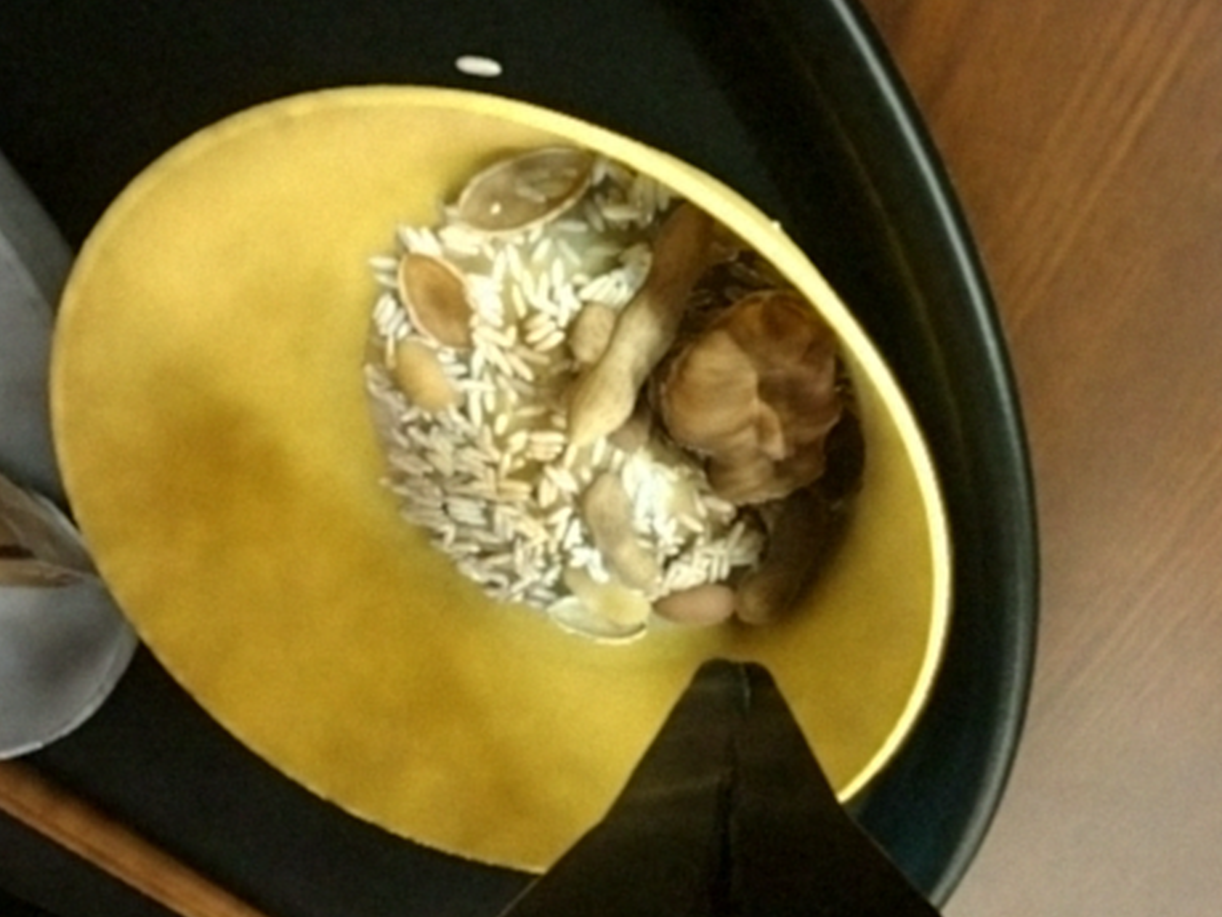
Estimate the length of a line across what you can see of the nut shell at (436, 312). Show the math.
True size ≈ 1.4 cm
Endpoints: (433, 255), (439, 348)
Apparent size = sqrt((439 - 433)^2 + (348 - 255)^2) = 93 px
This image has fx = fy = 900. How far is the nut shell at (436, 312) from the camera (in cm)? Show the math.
Depth = focal length * true size / apparent size = 900 * 1.4 / 93 = 13.5 cm
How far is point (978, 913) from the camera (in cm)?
21.9
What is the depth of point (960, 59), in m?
0.127
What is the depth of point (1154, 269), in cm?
13.7
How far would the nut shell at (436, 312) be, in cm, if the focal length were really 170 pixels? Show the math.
Depth = focal length * true size / apparent size = 170 * 1.4 / 93 = 2.6 cm
